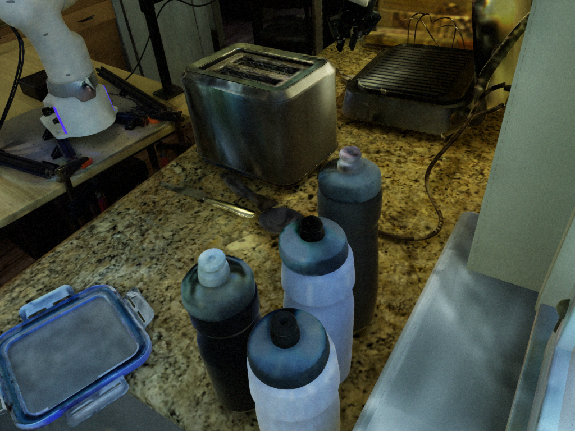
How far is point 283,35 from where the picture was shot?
2.887 meters

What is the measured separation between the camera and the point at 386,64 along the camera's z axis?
1.063 metres

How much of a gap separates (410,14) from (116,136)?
0.883 metres

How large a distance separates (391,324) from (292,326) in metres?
0.318

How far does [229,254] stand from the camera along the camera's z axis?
0.747 meters

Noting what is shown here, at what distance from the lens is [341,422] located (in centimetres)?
52.1

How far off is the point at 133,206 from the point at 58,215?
838 millimetres

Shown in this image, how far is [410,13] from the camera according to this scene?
1.304 meters

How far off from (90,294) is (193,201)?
25.4 cm

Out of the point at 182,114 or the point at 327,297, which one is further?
the point at 182,114

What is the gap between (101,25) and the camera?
8.121 feet

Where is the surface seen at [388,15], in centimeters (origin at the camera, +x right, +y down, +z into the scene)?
(29.3, -57.8, 133.8)

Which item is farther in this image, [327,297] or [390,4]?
[390,4]

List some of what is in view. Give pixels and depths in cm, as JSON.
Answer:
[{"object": "silver toaster", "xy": [247, 93], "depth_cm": 76.0}, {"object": "blue container lid", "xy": [53, 366], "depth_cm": 60.3}]

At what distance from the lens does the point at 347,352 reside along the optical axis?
1.714ft

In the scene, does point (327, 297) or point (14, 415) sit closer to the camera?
point (327, 297)

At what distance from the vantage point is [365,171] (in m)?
0.471

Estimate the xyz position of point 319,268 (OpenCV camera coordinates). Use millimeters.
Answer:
(29, 48, 423)
